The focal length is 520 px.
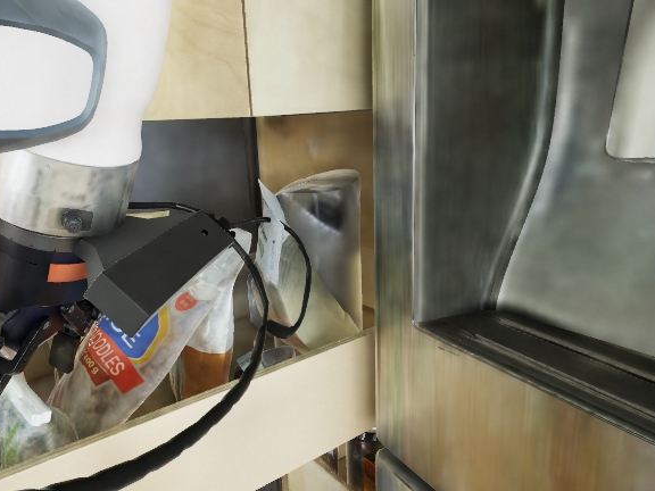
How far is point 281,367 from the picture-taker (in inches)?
17.38

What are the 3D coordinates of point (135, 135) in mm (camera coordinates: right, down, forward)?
(-118, -68, 318)

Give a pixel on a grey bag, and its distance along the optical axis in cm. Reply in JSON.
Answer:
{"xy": [336, 198], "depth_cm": 58.6}

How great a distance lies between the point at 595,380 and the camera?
0.32 meters

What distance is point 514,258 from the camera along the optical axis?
421 millimetres

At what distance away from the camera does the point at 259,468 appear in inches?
17.52

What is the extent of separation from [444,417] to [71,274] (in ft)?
0.92

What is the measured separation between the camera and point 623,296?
0.36 metres

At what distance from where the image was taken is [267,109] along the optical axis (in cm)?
39.0

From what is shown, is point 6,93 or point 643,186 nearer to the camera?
point 6,93

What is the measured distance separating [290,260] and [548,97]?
10.65 inches

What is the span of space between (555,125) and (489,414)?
0.23 meters

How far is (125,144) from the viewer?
0.31 meters

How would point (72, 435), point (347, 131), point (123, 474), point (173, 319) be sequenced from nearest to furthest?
point (123, 474) < point (72, 435) < point (173, 319) < point (347, 131)

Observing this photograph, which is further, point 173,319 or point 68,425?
point 173,319

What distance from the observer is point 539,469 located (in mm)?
326

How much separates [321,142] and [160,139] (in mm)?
264

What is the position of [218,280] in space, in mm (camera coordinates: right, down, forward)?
(-106, 34, 505)
